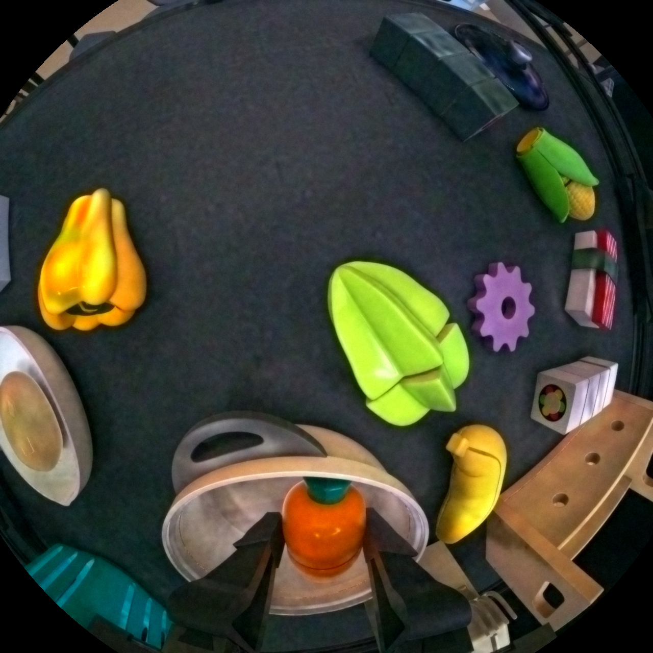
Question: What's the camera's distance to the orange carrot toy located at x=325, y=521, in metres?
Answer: 0.081 metres.

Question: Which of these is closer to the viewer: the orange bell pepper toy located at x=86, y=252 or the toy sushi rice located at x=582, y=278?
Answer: The orange bell pepper toy.

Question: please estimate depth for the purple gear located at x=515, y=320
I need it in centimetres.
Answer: 13.2 centimetres.

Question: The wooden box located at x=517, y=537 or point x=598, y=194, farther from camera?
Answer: Point x=598, y=194.

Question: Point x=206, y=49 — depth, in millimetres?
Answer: 95 millimetres.

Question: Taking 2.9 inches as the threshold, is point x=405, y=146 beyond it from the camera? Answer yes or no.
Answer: Yes.

